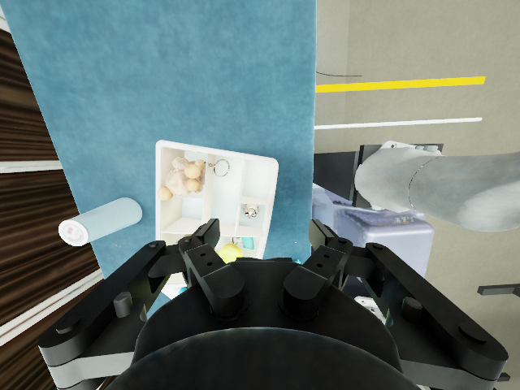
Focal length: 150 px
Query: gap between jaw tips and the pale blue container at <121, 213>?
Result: 43.8 centimetres.
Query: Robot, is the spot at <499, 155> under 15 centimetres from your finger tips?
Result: Nope.
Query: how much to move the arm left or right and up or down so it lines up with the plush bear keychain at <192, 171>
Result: 8.5 centimetres left, then 5.0 centimetres up.
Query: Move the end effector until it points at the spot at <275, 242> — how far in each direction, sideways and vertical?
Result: 3.8 centimetres right, then 19.0 centimetres down.
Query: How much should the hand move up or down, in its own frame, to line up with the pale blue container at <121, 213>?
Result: 7.1 centimetres down.
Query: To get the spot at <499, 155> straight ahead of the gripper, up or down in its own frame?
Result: Up.
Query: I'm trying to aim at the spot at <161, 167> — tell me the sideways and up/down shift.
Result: 12.5 centimetres left, then 5.4 centimetres up.
